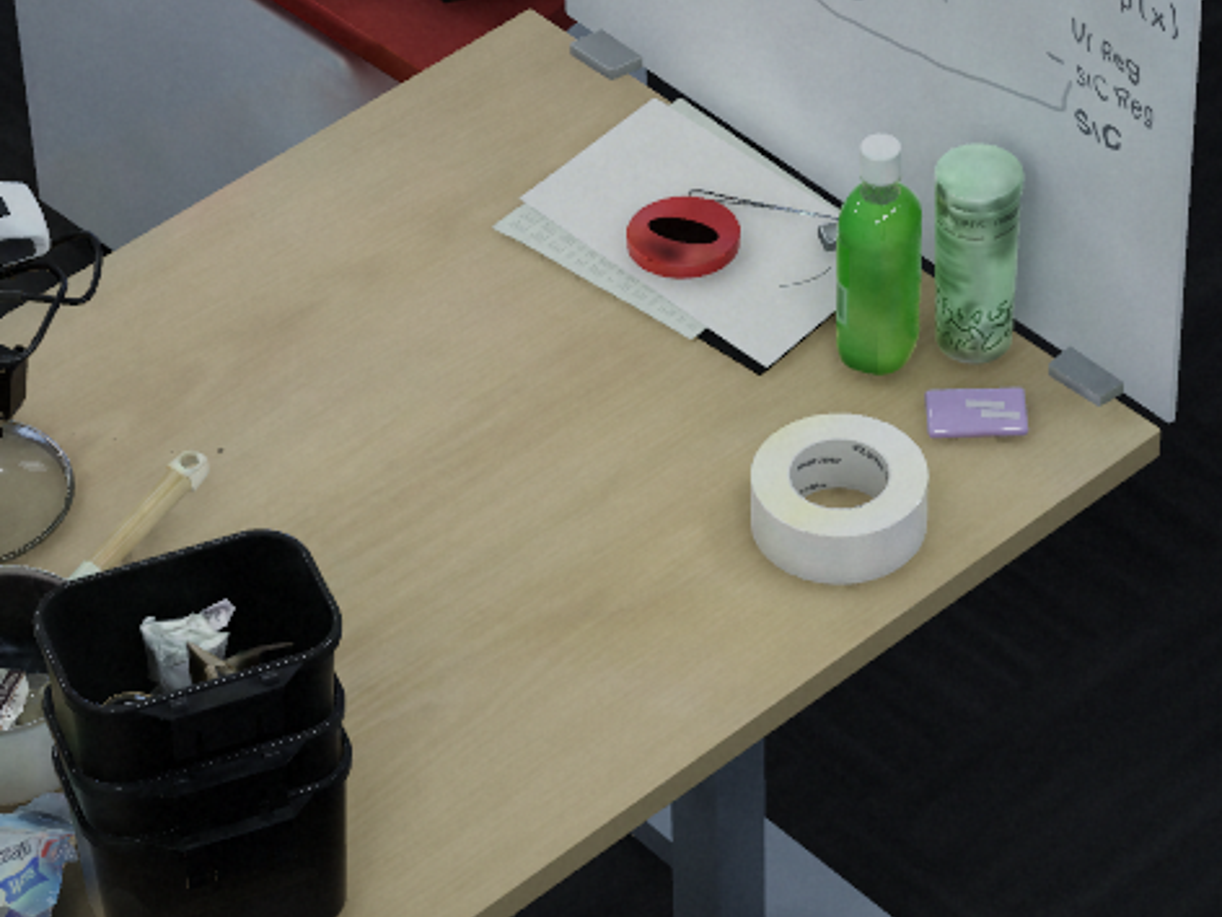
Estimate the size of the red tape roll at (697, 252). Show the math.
Physical size ≈ 9.1 cm
Opposite edges: (626, 238), (739, 238)
Apparent size = 739 - 626 = 113 px
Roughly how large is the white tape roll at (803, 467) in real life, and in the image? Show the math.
Physical size ≈ 13.2 cm
Opposite edges: (750, 499), (926, 499)
Apparent size = 926 - 750 = 176 px
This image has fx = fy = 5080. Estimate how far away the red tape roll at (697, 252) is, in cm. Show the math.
Depth = focal length * physical size / apparent size = 5080 * 9.1 / 113 = 409.1 cm
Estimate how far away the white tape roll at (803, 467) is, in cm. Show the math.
Depth = focal length * physical size / apparent size = 5080 * 13.2 / 176 = 381.0 cm
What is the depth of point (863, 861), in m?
4.645
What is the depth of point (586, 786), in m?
3.664
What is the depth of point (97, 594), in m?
3.415
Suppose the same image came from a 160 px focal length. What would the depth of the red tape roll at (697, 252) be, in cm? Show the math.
Depth = focal length * physical size / apparent size = 160 * 9.1 / 113 = 12.9 cm
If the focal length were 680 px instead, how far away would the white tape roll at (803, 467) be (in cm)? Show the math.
Depth = focal length * physical size / apparent size = 680 * 13.2 / 176 = 51.0 cm
